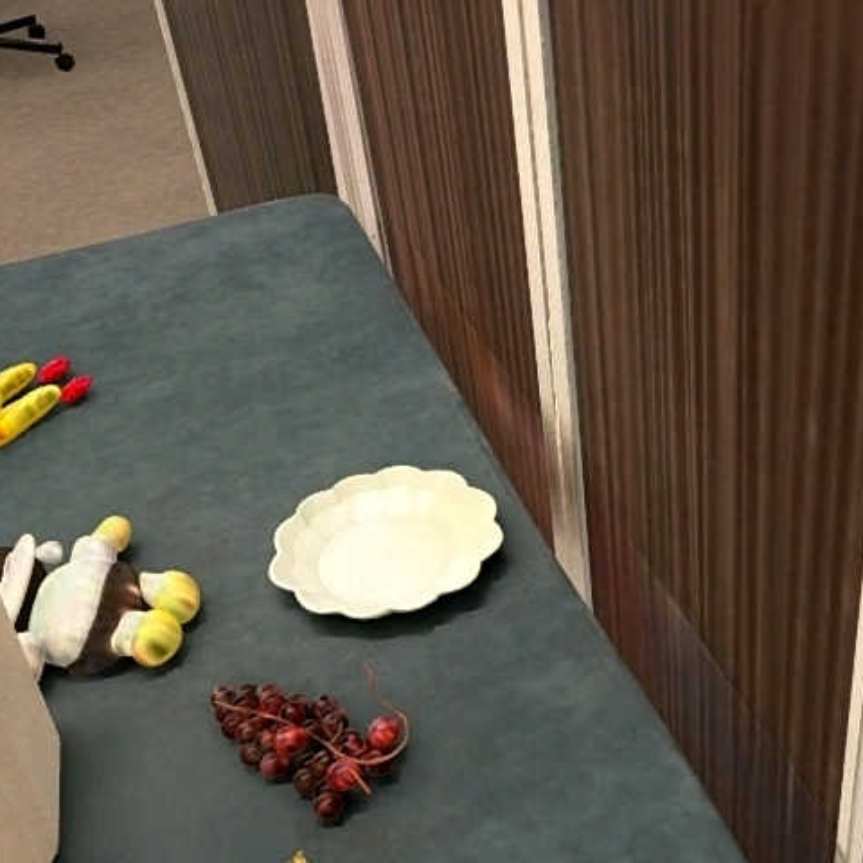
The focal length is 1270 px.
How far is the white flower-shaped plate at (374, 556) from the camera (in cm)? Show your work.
Real size: about 17.0 cm
Edges: (270, 570), (493, 516)
Size in the image = sqrt((493 - 270)^2 + (570 - 516)^2) = 229 px
Distance = focal length * real size / size in the image = 1270 * 17.0 / 229 = 94.3 cm
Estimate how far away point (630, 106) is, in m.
0.91
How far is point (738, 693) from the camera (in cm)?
104.8
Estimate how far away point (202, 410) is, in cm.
114.7
